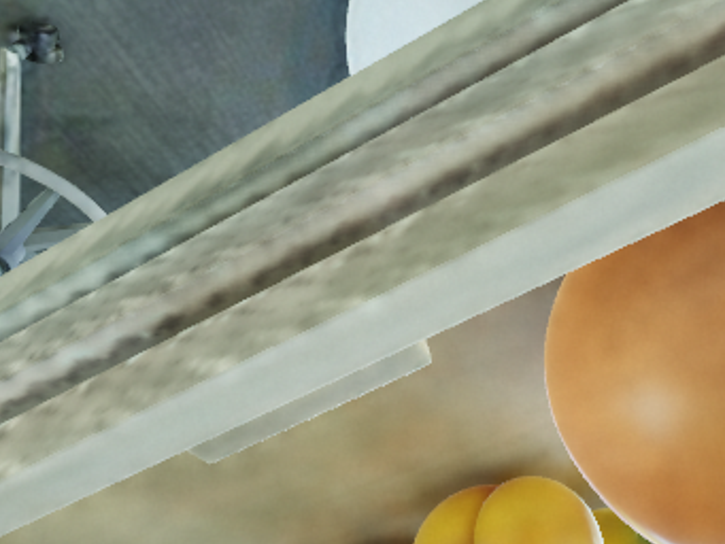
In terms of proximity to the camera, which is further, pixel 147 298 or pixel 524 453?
pixel 524 453

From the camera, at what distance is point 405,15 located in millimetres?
1087

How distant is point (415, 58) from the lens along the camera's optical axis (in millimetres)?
83

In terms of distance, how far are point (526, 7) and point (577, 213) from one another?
44 mm

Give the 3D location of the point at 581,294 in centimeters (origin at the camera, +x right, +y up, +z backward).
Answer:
(3.7, -0.4, -8.5)

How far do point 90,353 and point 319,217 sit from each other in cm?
3.8

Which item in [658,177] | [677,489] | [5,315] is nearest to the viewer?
[658,177]

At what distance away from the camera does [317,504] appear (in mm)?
168

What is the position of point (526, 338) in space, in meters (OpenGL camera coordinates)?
(0.042, -0.017, -0.131)

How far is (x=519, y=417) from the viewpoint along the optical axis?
0.153m

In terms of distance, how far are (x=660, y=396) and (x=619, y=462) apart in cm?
1.4

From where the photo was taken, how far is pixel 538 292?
0.122m

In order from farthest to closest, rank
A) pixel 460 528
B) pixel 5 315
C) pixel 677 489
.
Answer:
pixel 460 528, pixel 5 315, pixel 677 489

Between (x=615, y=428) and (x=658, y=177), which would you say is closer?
(x=658, y=177)

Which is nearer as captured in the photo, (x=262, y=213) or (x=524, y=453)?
(x=262, y=213)

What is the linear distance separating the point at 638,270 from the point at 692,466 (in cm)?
2.8

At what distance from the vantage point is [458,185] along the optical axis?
0.215ft

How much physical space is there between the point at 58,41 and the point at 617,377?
119.1 centimetres

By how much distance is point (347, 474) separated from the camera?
160 millimetres

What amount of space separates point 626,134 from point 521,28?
0.035 meters

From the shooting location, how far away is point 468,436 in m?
0.156

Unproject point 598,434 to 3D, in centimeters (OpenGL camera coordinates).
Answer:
(3.7, -2.5, -7.7)

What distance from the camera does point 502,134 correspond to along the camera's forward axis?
6.2cm
